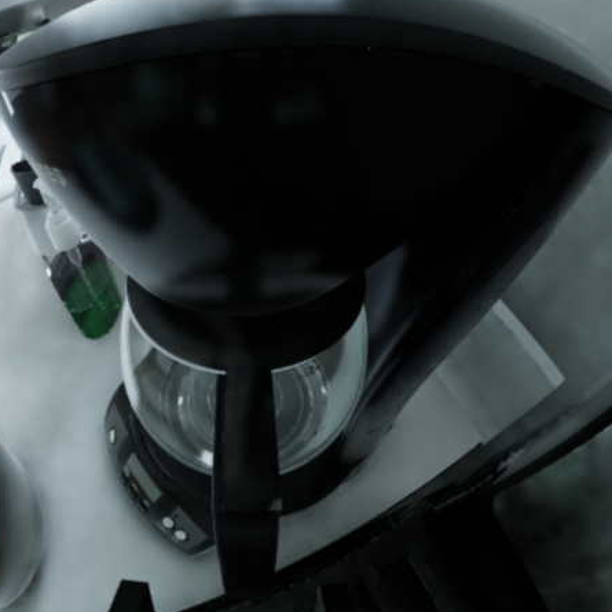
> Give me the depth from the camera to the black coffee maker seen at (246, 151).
~0.055 meters
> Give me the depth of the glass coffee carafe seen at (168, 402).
~0.147 meters
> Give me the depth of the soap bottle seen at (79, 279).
~0.279 meters
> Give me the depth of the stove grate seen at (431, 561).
~0.218 meters
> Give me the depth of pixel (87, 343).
~0.336 meters
